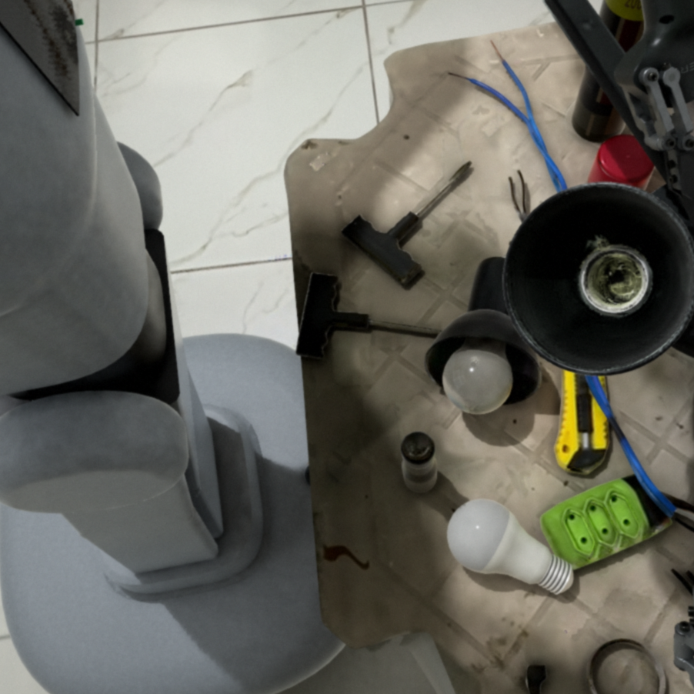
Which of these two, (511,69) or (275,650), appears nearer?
(511,69)

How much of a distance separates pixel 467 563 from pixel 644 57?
0.39m

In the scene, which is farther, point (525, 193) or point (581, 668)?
point (525, 193)

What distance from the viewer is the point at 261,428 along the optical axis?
1268 mm

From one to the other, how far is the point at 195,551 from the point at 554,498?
0.51m

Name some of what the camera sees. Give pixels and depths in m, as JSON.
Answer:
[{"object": "white light bulb", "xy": [501, 537], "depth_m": 0.660}, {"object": "green power strip", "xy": [627, 520], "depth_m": 0.688}, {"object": "small cylinder", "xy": [425, 468], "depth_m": 0.655}]

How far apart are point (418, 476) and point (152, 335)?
9.33 inches

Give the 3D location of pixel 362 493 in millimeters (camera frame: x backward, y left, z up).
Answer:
(-737, -13, -127)

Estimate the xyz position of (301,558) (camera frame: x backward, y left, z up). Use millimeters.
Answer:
(-1197, 63, -297)

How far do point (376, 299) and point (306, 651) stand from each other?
1.963 feet

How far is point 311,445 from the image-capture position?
2.481 ft

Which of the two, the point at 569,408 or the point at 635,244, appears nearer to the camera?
the point at 635,244

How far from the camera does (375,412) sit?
763mm

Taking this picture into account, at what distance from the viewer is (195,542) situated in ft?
3.29

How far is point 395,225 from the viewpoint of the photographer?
816mm

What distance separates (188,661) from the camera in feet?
3.81

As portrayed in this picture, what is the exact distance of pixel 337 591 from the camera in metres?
0.71

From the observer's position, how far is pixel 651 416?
74.1 cm
